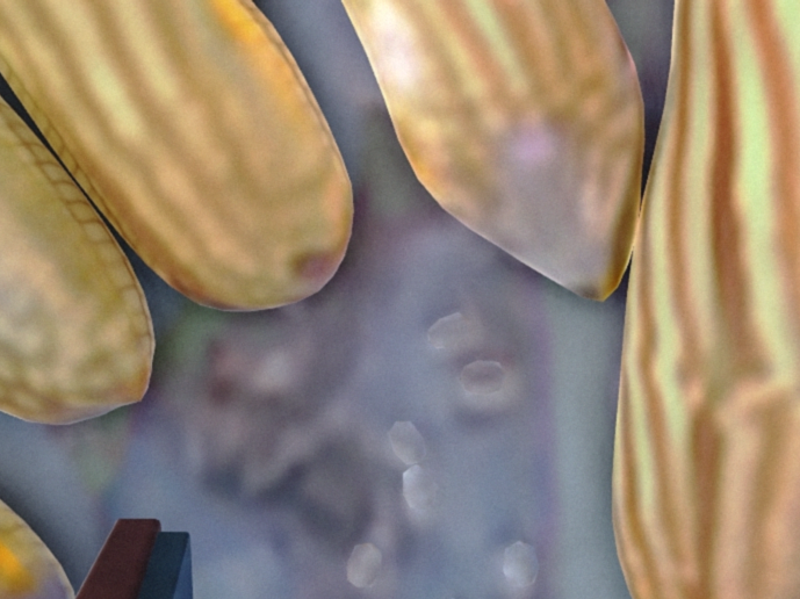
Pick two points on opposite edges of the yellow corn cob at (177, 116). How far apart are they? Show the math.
Real size ≈ 4.7 cm
Edges: (79, 184), (284, 44)
Size in the image = √((284 − 79)² + (184 − 44)²) = 248 px
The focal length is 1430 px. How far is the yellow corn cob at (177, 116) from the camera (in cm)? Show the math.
Distance from the camera = focal length × real size ÷ size in the image = 1430 × 4.7 ÷ 248 = 27.1 cm
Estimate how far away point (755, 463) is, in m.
0.249
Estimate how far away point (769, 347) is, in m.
0.248
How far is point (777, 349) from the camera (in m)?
0.247
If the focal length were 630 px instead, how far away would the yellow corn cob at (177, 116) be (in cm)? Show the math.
Distance from the camera = focal length × real size ÷ size in the image = 630 × 4.7 ÷ 248 = 11.9 cm
